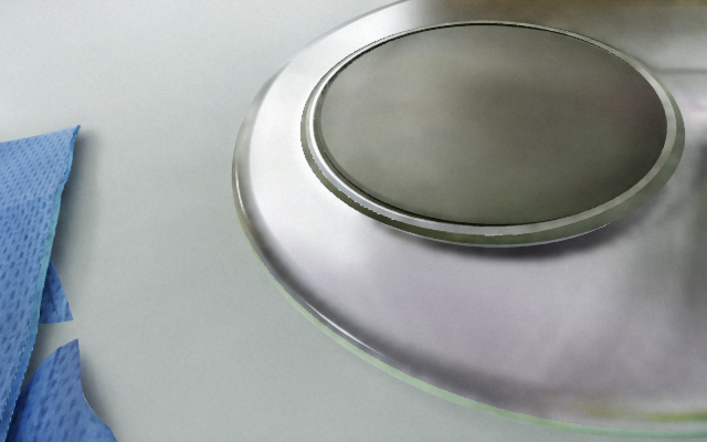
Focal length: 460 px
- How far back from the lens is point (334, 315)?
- About 0.112 m
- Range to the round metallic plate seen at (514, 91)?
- About 0.163 m
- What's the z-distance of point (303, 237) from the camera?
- About 0.131 m
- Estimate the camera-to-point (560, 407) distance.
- About 0.093 m
